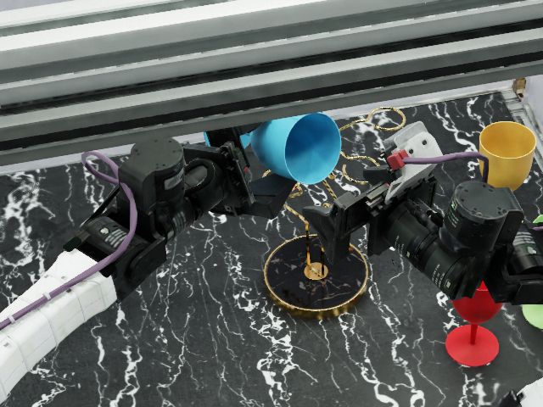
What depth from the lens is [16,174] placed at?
211.8 cm

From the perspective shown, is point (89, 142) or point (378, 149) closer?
point (89, 142)

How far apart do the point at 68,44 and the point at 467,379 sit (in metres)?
1.17

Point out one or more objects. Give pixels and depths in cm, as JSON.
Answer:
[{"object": "gold wine glass rack", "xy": [316, 281], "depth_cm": 189.2}]

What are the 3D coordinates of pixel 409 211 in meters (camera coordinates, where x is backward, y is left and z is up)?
(-1.318, -0.143, -0.008)

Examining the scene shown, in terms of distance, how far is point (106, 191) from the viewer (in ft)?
6.82

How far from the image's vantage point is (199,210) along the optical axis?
4.646 ft

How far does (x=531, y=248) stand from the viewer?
1.32m

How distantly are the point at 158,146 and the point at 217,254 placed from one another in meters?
0.63

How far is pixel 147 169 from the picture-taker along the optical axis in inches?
52.43

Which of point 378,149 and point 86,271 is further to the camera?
point 378,149

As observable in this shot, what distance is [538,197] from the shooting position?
2.03 meters

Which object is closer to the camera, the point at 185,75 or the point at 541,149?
the point at 185,75

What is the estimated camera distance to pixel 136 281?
1356mm

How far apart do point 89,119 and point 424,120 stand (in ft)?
4.87

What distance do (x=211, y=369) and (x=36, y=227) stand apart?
1.359ft

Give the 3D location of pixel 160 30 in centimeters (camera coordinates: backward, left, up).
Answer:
(-72.9, 6.4, 10.0)

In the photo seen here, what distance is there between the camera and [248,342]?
72.38 inches
